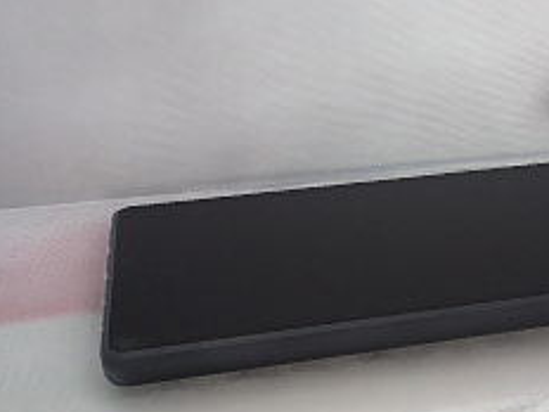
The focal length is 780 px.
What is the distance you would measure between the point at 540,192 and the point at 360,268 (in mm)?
68

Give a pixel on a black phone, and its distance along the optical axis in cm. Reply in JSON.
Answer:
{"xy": [377, 256], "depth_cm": 20.0}

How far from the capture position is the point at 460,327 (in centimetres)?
17.9

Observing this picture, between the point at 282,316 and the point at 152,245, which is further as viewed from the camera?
the point at 152,245

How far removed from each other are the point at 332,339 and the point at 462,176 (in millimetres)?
87

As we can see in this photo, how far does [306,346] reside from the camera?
0.175 m

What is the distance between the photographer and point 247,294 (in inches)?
7.39

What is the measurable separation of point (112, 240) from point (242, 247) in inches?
1.42

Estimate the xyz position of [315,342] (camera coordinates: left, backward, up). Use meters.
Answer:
(-0.009, -0.175, -0.031)

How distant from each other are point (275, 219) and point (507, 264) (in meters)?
0.065

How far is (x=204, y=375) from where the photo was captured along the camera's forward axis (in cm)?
17.5

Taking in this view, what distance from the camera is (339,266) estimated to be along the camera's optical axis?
0.197 meters

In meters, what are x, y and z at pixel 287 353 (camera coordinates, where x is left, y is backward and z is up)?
(-0.003, -0.175, -0.033)

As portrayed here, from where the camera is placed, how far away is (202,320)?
0.179m

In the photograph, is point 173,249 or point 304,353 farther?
point 173,249

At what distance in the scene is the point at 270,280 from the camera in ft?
0.632

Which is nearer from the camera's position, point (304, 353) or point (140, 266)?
point (304, 353)

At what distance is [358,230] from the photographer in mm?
212
